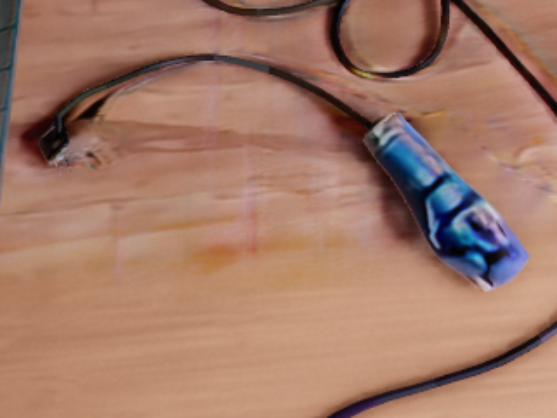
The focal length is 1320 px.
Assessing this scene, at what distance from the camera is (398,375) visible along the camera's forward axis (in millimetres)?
1356

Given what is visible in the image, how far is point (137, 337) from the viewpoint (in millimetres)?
1349

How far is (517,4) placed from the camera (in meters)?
1.432

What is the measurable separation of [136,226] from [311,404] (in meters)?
0.255

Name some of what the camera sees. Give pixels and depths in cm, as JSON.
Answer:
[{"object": "black power plug", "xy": [56, 153], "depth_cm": 134.3}]

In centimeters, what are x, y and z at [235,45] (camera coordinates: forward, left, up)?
(140.6, 4.6, 17.4)

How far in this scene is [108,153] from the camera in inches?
54.30

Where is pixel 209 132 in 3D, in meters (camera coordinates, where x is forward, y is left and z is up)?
(1.389, 0.072, 0.080)

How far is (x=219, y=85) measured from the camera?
1.398 metres

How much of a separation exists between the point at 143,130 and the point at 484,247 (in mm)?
373

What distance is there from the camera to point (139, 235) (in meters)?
1.367

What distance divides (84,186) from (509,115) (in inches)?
17.94

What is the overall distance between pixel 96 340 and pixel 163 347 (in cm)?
6.8

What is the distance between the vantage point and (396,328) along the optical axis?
4.476ft

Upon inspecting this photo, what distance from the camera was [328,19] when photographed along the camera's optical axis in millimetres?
1417
